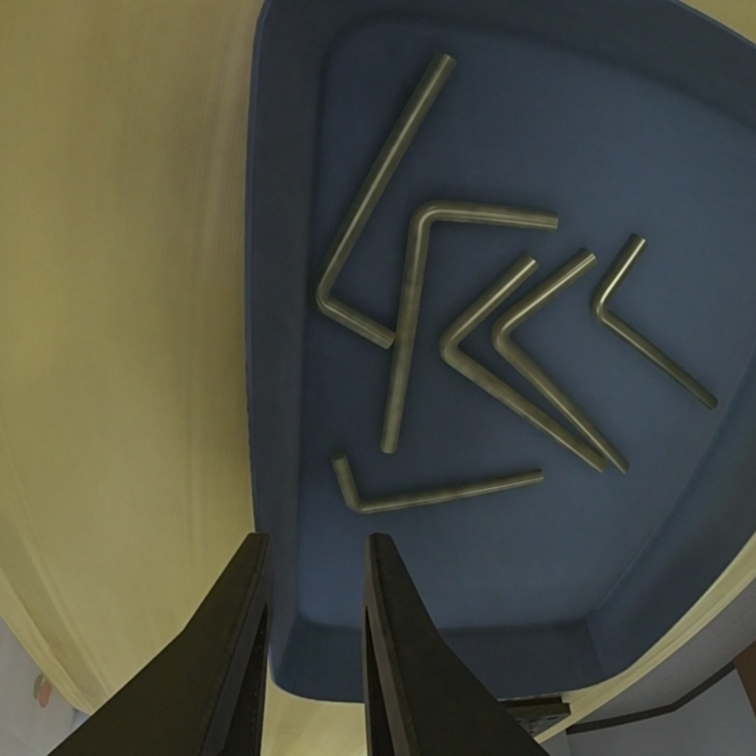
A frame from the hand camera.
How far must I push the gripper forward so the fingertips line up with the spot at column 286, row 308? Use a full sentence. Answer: Moving straight along its axis, the tool tip reaches the level of the spot at column 286, row 308 after 3.6 centimetres.
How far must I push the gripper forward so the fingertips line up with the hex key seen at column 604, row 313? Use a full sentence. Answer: Moving straight along its axis, the tool tip reaches the level of the hex key seen at column 604, row 313 after 4.7 centimetres.
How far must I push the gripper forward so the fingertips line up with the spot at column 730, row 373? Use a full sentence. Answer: Moving straight along its axis, the tool tip reaches the level of the spot at column 730, row 373 after 4.9 centimetres.
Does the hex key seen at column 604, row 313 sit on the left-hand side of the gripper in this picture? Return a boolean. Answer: False
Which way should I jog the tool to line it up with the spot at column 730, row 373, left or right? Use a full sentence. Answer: To bring the tool in line with the spot at column 730, row 373, nudge it right.
